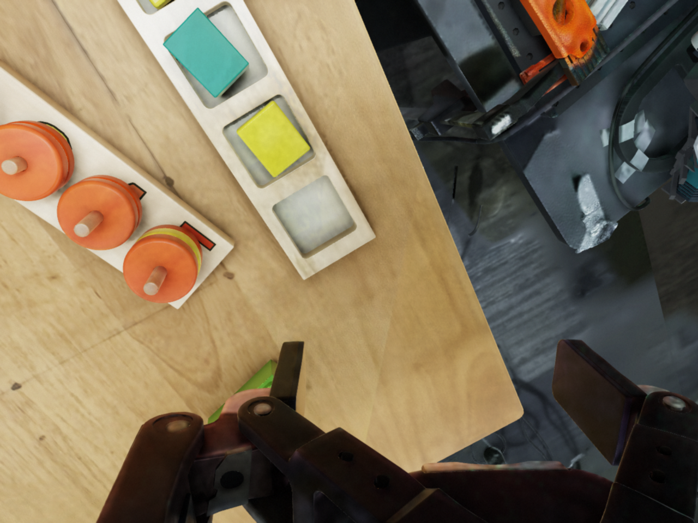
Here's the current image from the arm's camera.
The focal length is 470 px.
Which is the more faraway one, the orange spirit level at column 569, row 43 or the yellow block at column 280, row 139?
Answer:
orange spirit level
What is the true 3D distance from the yellow block at column 280, row 139 to the orange token at column 157, row 244, in millimetres? Number only.
Answer:
86
Quick one: point column 464, row 347 nearer the lens than the orange token at column 157, row 244? (Y/N)
Answer:
N
What distance separates the green block at column 203, row 37 from the camera, in millimetres? Number only.
Answer:
217
Need the closer of point column 299, row 439 and point column 114, row 243 to the camera.
Answer:
point column 299, row 439
Which of these is closer to the viewer: point column 392, row 320 or point column 463, row 495?
Answer:
point column 463, row 495
